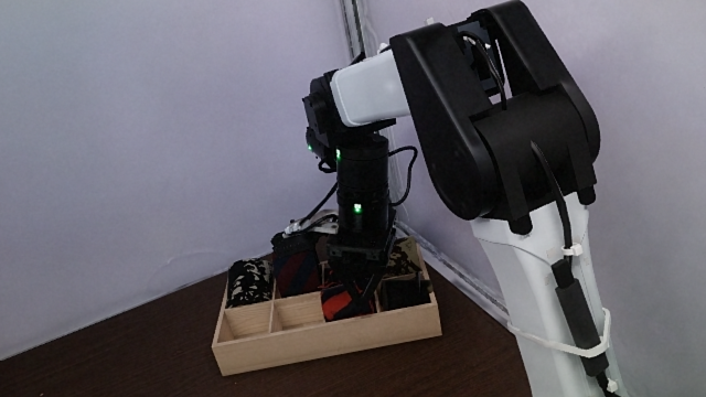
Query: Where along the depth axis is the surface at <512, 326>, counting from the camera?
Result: 40.0 centimeters
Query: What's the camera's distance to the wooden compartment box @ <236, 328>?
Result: 85.7 centimeters
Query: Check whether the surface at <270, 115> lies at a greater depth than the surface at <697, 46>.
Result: yes
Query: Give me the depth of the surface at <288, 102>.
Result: 102.8 centimeters
